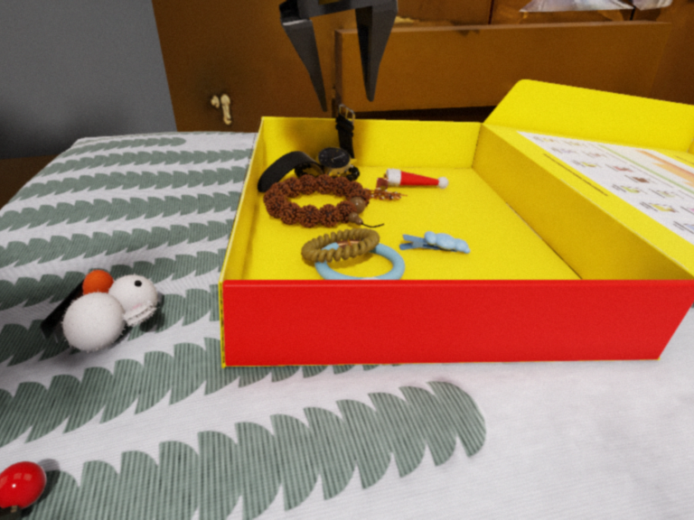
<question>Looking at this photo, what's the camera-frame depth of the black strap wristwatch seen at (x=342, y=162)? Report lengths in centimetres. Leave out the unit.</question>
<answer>50.4</answer>
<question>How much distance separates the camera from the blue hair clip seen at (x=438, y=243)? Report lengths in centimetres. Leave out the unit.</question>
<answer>36.3</answer>
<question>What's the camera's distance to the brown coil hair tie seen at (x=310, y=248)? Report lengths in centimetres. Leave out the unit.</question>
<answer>33.0</answer>
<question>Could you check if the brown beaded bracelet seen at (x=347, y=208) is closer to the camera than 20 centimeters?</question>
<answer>No.</answer>
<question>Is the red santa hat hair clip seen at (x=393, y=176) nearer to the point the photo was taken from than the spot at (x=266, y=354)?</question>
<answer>No.</answer>
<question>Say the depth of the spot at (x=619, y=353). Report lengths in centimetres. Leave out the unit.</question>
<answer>26.9</answer>
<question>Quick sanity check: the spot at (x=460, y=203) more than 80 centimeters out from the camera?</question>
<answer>No.</answer>
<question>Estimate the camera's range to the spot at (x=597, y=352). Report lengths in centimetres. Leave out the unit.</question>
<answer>26.7</answer>
